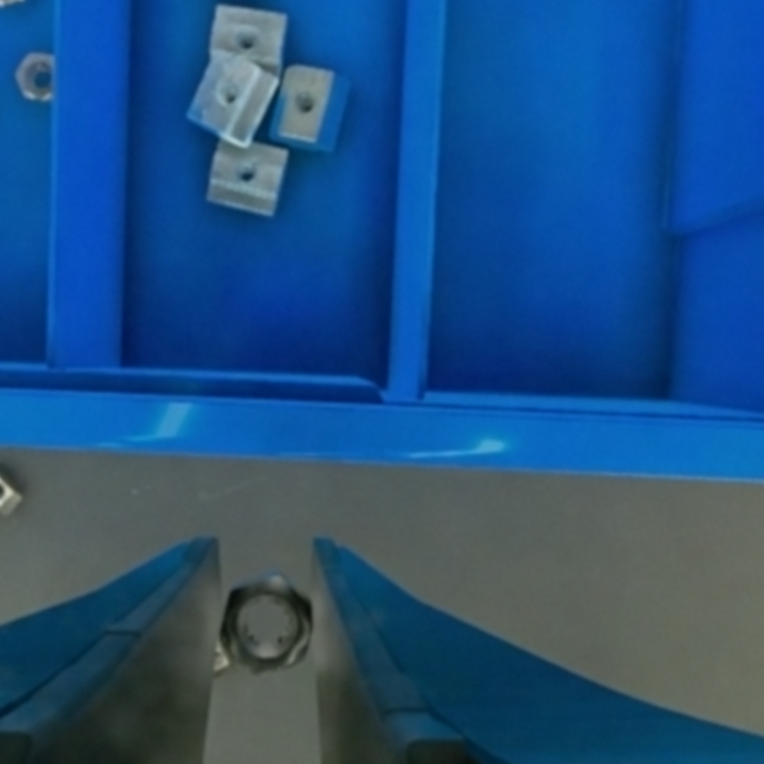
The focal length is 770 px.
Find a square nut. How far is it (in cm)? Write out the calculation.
Pixel: (213, 95)
Edges: (215, 133), (249, 62)
Span in the image = √((249 - 215)² + (133 - 62)²) = 79 px
True span ≈ 2.0 cm
Distance = focal length × true span / span in the image = 770 × 2.0 / 79 = 19.5 cm
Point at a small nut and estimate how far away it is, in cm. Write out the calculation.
Pixel: (232, 195)
Edges: (212, 167), (281, 184)
Span in the image = √((281 - 212)² + (184 - 167)²) = 71 px
True span ≈ 2.0 cm
Distance = focal length × true span / span in the image = 770 × 2.0 / 71 = 21.7 cm
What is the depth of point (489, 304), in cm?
22.4
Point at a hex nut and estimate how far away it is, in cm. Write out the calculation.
Pixel: (300, 623)
Edges: (255, 676), (279, 571)
Span in the image = √((279 - 255)² + (676 - 571)²) = 108 px
True span ≈ 1.5 cm
Distance = focal length × true span / span in the image = 770 × 1.5 / 108 = 10.7 cm
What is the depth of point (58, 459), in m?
0.24
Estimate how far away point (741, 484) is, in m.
0.23
